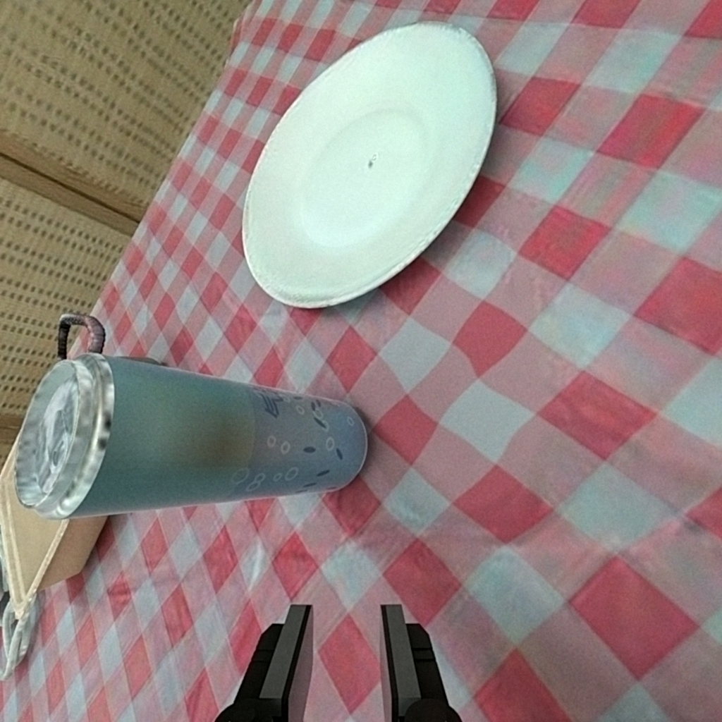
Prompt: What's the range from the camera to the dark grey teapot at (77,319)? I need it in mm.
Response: The camera is 320 millimetres from the dark grey teapot at (77,319).

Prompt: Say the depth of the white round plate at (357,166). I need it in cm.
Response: Maybe 27.7 centimetres.

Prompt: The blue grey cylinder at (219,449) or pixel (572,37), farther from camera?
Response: pixel (572,37)

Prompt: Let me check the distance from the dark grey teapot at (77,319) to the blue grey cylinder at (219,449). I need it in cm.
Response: It's about 26.5 centimetres.

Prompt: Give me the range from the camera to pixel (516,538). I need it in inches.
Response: About 6.7 inches.

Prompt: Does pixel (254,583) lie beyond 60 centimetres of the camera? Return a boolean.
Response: false

